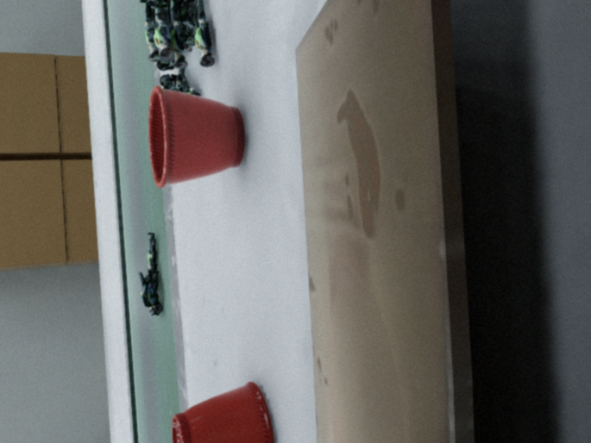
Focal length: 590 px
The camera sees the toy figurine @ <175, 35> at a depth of 0.27 m.
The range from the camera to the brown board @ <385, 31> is 0.09 m.
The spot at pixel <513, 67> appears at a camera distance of 0.09 m.
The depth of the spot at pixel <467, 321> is 0.08 m.
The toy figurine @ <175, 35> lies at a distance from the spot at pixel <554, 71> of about 0.22 m.
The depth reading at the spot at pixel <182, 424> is 0.22 m.
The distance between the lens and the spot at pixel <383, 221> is 0.10 m.
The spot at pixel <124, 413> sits 0.80 m from the camera.
